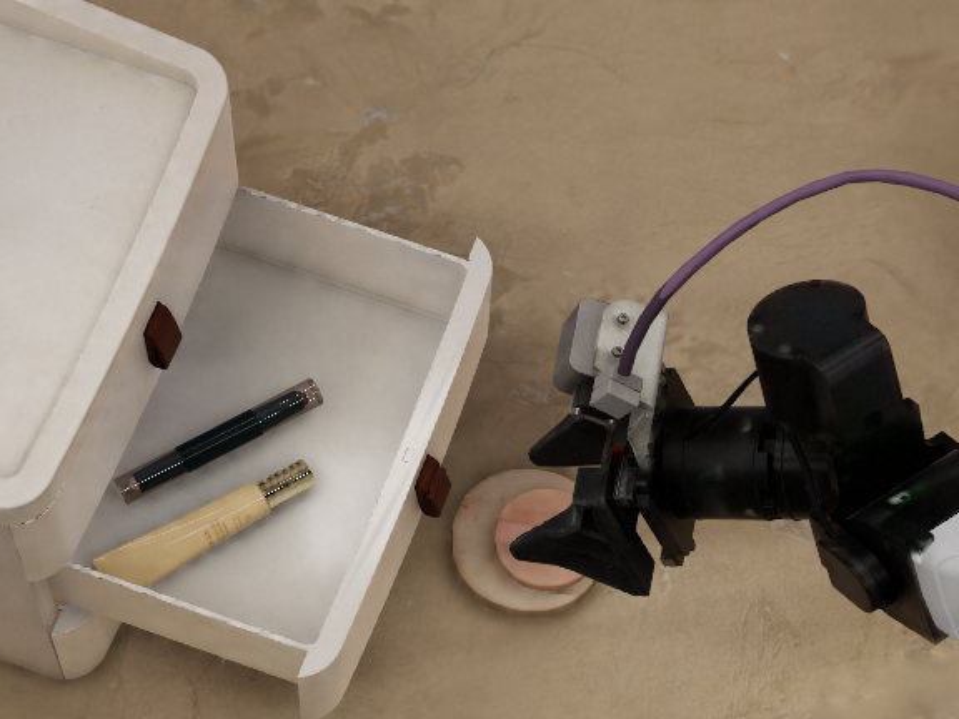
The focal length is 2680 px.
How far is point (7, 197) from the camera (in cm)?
135.7
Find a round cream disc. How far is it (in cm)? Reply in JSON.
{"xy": [475, 563], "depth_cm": 152.7}
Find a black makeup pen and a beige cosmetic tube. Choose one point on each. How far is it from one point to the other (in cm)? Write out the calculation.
Black makeup pen: at (198, 445), depth ≈ 145.8 cm
Beige cosmetic tube: at (212, 523), depth ≈ 144.0 cm
Offset across the image ≈ 4.4 cm
Depth offset = 145.8 − 144.0 = 1.8 cm
Total distance = √(offset across the image² + depth offset²) = √(4.4² + 1.8²) = 4.8 cm
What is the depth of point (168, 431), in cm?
147.9
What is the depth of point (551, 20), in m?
1.679
